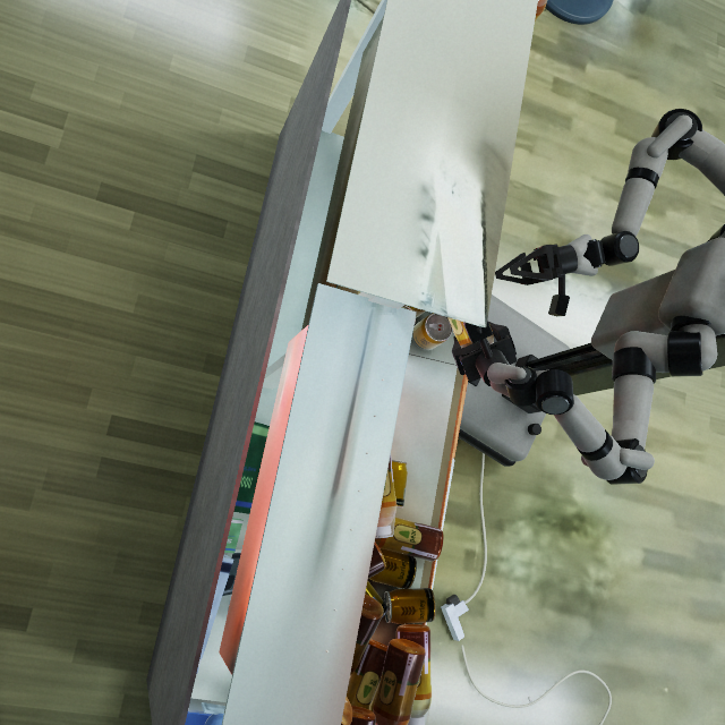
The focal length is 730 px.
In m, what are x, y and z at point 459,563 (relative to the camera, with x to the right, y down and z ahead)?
(0.338, 0.703, 2.535)

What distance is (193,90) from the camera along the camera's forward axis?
2.509 meters

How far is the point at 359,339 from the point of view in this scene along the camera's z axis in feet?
3.964

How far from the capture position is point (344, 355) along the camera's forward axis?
3.924 ft

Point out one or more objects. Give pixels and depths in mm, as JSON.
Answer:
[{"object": "long rectangular panel", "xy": [487, 178], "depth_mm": 1269}, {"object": "pear tea bottle", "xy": [399, 683], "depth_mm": 1338}, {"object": "gold can", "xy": [416, 598], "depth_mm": 1433}]

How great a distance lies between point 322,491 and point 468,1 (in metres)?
0.911

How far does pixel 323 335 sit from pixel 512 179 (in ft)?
6.296

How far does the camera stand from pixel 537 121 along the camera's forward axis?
2.943m

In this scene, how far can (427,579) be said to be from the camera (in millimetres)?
1510

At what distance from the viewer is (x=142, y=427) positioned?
2279mm

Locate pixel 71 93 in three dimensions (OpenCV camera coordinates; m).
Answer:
(-0.952, -0.882, 2.378)

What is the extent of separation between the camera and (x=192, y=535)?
1.982m

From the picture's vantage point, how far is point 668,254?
9.990 ft

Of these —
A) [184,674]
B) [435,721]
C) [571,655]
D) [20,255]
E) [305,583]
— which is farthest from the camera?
[571,655]

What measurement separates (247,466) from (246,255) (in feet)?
2.565

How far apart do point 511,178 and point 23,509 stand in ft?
6.867

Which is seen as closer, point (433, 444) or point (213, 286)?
point (433, 444)

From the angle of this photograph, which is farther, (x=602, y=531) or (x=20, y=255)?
(x=602, y=531)
